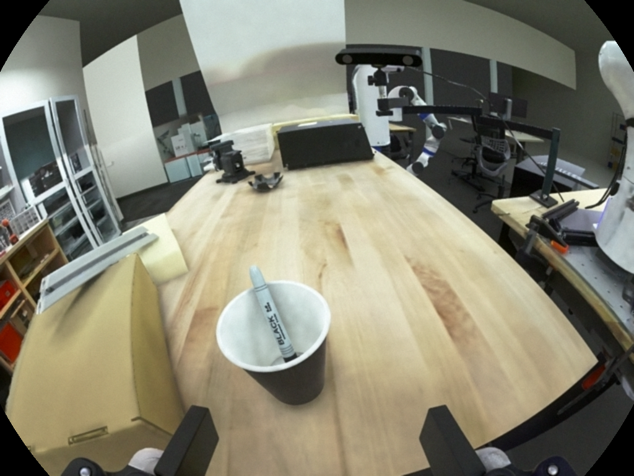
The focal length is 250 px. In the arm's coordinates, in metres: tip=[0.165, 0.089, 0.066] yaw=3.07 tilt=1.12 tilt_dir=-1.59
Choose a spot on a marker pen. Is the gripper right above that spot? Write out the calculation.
Marker pen: at (278, 336)
Where the gripper would land: (337, 452)
Error right in the image ≈ -0.041 m
Error up in the image ≈ 0.089 m
Image right, in the arm's axes = (cos(yaw), sin(yaw)) = (cos(3.07), sin(3.07)) = (-0.997, 0.072)
Image up, in the arm's axes = (-sin(yaw), cos(yaw)) = (-0.072, -0.997)
Move = error right × image right + error up × image up = -0.041 × (-0.997, 0.072) + 0.089 × (-0.072, -0.997) = (0.034, -0.092) m
Target = tip + move = (0.165, 0.089) + (0.034, -0.092) = (0.199, -0.003) m
Length of the move = √(0.034² + (-0.092)²) = 0.098 m
Lined up (within 0.02 m)? 0.098 ≥ 0.02, so no
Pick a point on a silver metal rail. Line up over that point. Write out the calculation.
Silver metal rail: at (63, 287)
Where the gripper would land: (337, 452)
Error right in the image ≈ -0.360 m
Error up in the image ≈ 0.108 m
Image right, in the arm's axes = (cos(yaw), sin(yaw)) = (cos(3.07), sin(3.07)) = (-0.997, 0.072)
Image up, in the arm's axes = (-sin(yaw), cos(yaw)) = (-0.072, -0.997)
Move = error right × image right + error up × image up = -0.360 × (-0.997, 0.072) + 0.108 × (-0.072, -0.997) = (0.351, -0.134) m
Target = tip + move = (0.165, 0.089) + (0.351, -0.134) = (0.516, -0.045) m
Length of the move = √(0.351² + (-0.134)²) = 0.376 m
Already lined up (within 0.02 m)? 0.376 ≥ 0.02, so no
